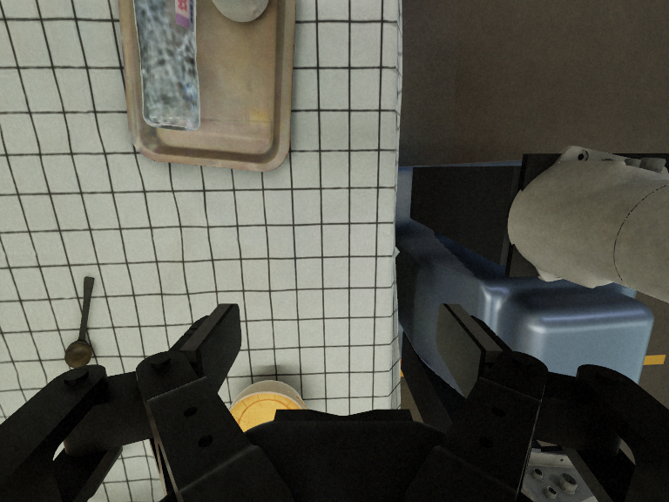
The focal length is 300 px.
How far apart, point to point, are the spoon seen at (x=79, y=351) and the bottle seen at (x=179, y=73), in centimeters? About 40.4 centimeters, straight-line.
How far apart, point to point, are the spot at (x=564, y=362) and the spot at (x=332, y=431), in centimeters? About 54.2 centimeters, straight-line.
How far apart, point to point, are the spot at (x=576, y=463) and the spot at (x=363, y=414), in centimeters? About 6.1 centimeters, straight-line.
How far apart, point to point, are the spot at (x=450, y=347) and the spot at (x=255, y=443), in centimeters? About 8.1 centimeters, straight-line.
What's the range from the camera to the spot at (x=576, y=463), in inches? It's 3.1 inches away.
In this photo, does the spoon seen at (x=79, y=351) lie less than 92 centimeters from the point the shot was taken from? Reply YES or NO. YES
